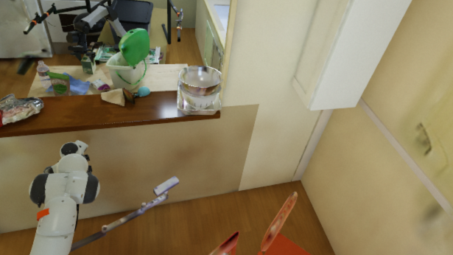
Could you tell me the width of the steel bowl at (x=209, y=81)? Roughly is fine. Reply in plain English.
About 25 cm, judging by the image.
